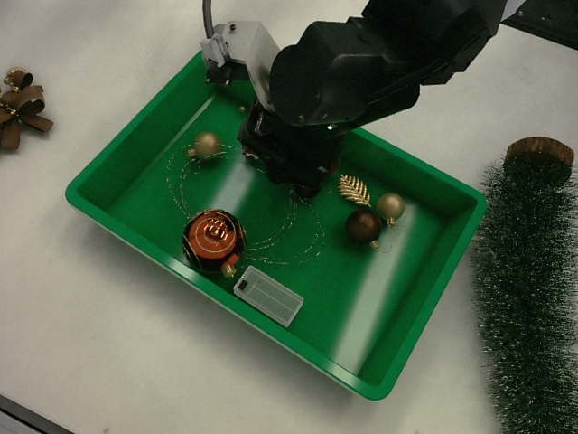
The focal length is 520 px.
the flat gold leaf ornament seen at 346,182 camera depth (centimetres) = 59.5
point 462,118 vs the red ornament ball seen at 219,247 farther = point 462,118
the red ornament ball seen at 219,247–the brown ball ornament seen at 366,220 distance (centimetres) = 15.4
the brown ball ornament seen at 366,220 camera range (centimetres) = 53.8
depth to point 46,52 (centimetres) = 68.0
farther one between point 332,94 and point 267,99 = point 267,99
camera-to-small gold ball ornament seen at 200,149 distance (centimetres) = 58.2
